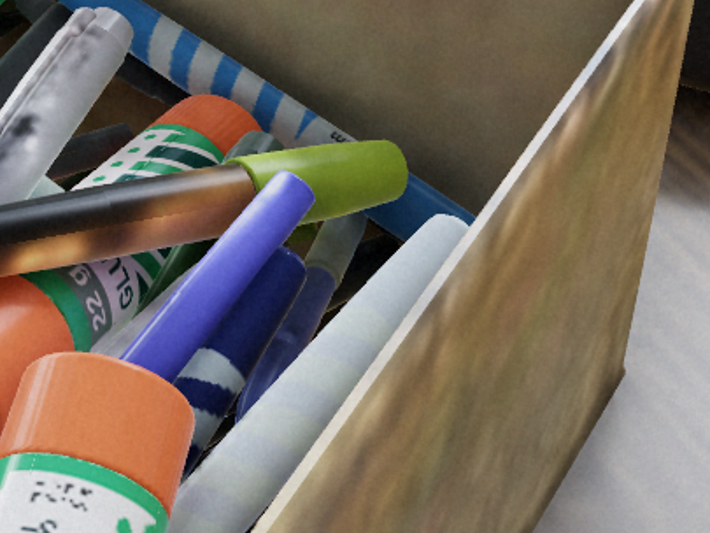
As seen in the photo, which lies farther from the camera: pixel <213, 521> or pixel <684, 454>?
pixel <684, 454>
What's the range from the camera to pixel <702, 53>?
15.4 in
What's the distance to pixel <512, 265> from the camera position?
8.6 in
Judge whether pixel <593, 30> lies more than 20 in away from the camera.
nope
Report the point-to-point distance between pixel <684, 454> and pixel <702, 53>.
4.7 in
